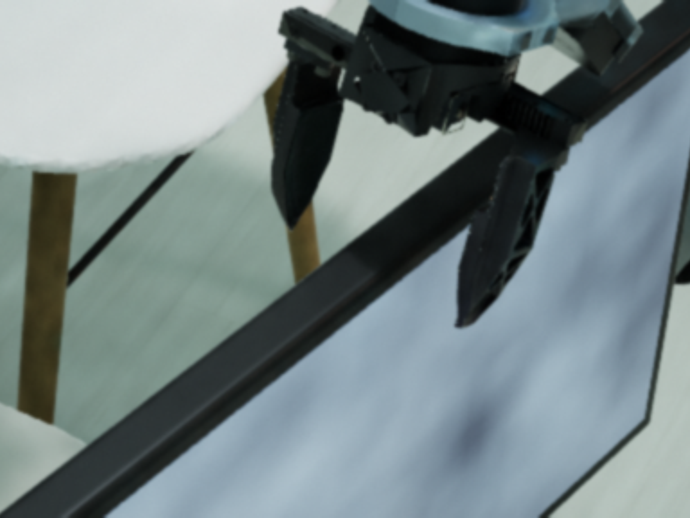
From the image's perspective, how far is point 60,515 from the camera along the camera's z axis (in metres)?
0.884

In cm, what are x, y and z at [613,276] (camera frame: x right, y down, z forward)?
(11.4, 0.7, 114.6)

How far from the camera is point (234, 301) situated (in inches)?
80.50

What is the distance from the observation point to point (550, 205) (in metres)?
1.060

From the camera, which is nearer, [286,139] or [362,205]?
[286,139]

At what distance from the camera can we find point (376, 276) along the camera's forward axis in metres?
0.975

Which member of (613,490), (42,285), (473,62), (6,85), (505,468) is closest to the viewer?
(473,62)

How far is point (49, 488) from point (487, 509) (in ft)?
1.027

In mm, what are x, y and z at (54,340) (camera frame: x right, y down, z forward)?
(-182, 51, 1691)

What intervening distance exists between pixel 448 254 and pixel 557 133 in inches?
3.15

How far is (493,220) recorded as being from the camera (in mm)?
950

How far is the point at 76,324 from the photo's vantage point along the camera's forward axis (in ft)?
6.624

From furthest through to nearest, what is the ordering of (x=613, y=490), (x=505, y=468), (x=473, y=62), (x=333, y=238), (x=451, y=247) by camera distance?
1. (x=333, y=238)
2. (x=613, y=490)
3. (x=505, y=468)
4. (x=451, y=247)
5. (x=473, y=62)

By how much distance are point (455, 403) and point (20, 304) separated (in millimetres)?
996

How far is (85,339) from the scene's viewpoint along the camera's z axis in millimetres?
2008

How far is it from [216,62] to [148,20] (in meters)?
0.052

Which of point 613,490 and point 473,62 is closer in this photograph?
point 473,62

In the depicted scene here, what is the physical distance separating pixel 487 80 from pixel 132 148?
2.029 ft

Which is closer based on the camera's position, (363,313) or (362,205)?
(363,313)

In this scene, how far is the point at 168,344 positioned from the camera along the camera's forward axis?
2.008 meters

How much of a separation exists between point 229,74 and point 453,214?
1.978ft

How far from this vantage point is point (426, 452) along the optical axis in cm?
108.0

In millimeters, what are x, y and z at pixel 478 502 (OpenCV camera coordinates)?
(57, 104, 1148)
